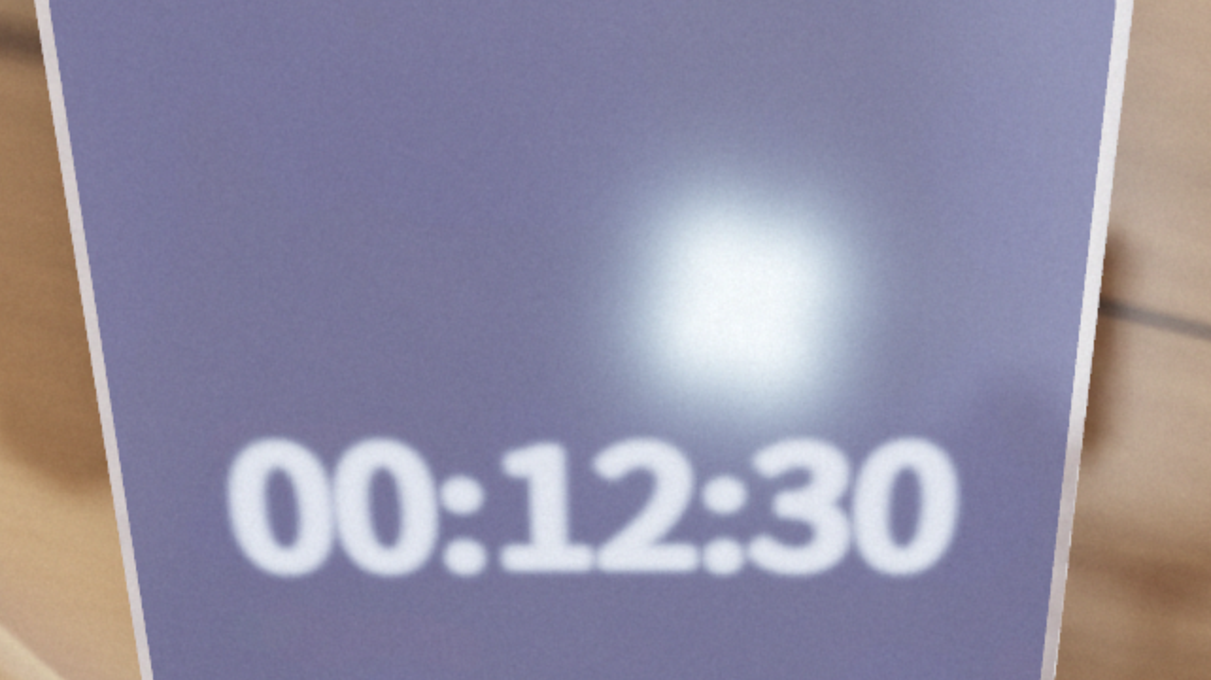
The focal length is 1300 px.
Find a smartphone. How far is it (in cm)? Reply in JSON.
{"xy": [592, 286], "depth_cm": 9.4}
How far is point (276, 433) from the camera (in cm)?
9.8
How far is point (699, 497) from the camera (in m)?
0.100
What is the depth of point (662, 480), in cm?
9.9
